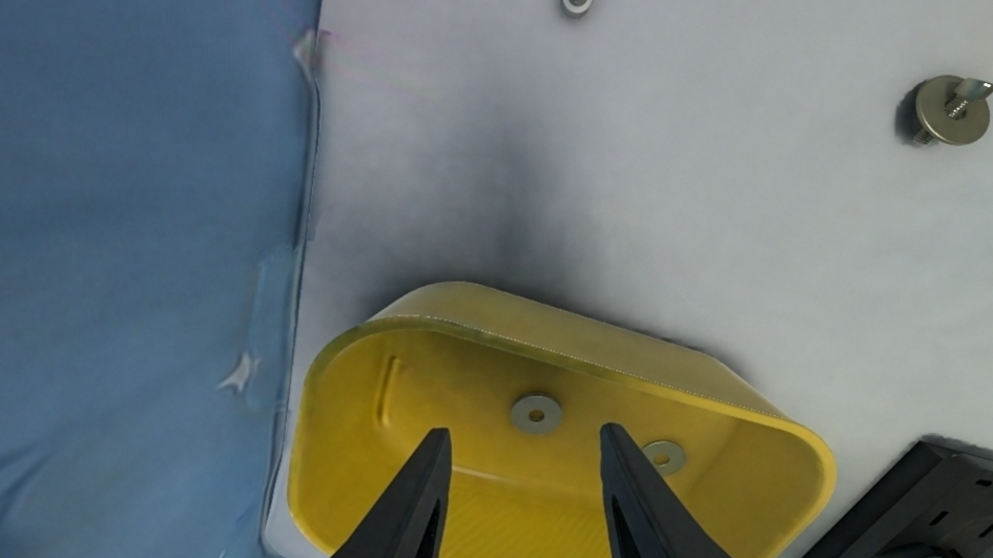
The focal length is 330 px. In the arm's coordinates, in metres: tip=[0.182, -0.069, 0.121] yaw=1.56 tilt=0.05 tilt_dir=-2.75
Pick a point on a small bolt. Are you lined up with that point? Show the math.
Small bolt: pixel (974, 85)
Where the gripper would land: (526, 351)
Error right in the picture ≈ 0.181 m
Error up in the picture ≈ 0.098 m
Picture right, in the arm's axes = (cos(yaw), sin(yaw)) = (cos(1.56), sin(1.56)) = (0.011, 1.000)
Picture up, in the arm's axes = (-sin(yaw), cos(yaw)) = (-1.000, 0.011)
Move = error right × picture right + error up × picture up = 0.181 × (0.011, 1.000) + 0.098 × (-1.000, 0.011) = (-0.096, 0.182) m
New position = tip + move = (0.182, -0.069) + (-0.096, 0.182) = (0.086, 0.113) m
Distance to move = √((-0.096)² + 0.182²) = 0.206 m
Lined up (within 0.02 m)? 0.206 ≥ 0.02, so no
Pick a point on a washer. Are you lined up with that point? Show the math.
Washer: pixel (926, 108)
Where the gripper would land: (526, 351)
Error right in the picture ≈ 0.171 m
Error up in the picture ≈ 0.090 m
Picture right, in the arm's axes = (cos(yaw), sin(yaw)) = (cos(1.56), sin(1.56)) = (0.011, 1.000)
Picture up, in the arm's axes = (-sin(yaw), cos(yaw)) = (-1.000, 0.011)
Move = error right × picture right + error up × picture up = 0.171 × (0.011, 1.000) + 0.090 × (-1.000, 0.011) = (-0.088, 0.172) m
New position = tip + move = (0.182, -0.069) + (-0.088, 0.172) = (0.094, 0.103) m
Distance to move = √((-0.088)² + 0.172²) = 0.193 m
Lined up (within 0.02 m)? 0.193 ≥ 0.02, so no
